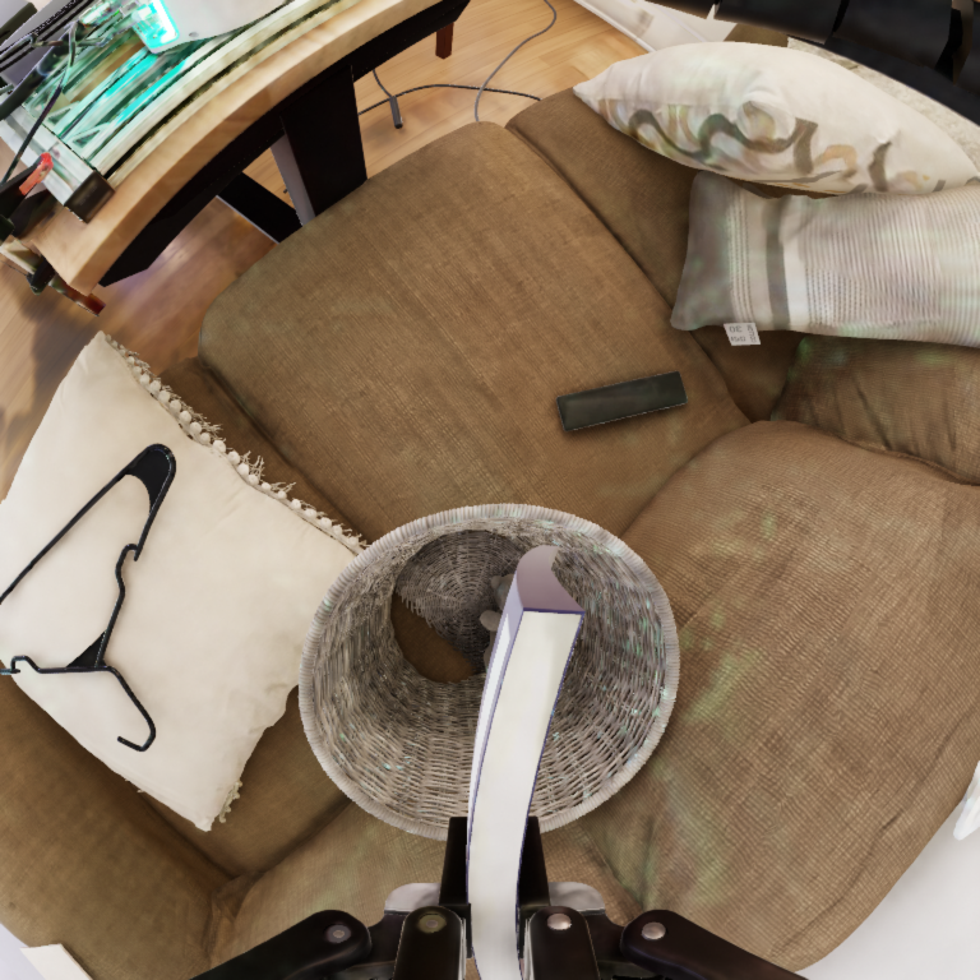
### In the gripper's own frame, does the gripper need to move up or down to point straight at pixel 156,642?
down

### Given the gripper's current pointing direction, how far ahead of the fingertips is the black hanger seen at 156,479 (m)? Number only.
0.27

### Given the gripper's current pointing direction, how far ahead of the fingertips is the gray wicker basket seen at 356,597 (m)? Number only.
0.27

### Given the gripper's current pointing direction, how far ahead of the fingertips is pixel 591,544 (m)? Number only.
0.25

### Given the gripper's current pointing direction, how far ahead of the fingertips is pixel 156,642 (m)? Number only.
0.29

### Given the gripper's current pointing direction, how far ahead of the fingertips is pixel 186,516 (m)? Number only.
0.32

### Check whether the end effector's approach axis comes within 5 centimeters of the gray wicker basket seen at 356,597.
No

